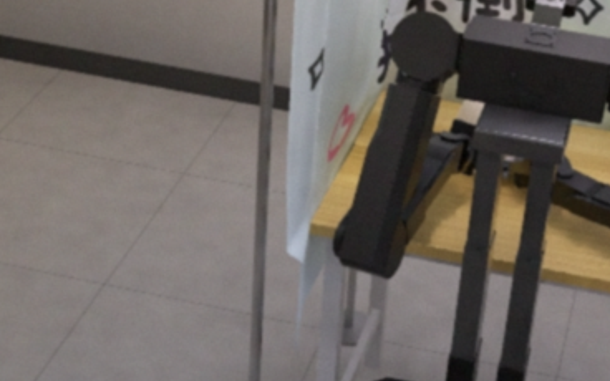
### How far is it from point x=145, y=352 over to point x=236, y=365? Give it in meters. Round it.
0.2

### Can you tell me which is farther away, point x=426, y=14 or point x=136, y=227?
point x=136, y=227

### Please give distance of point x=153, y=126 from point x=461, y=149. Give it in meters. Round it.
2.0

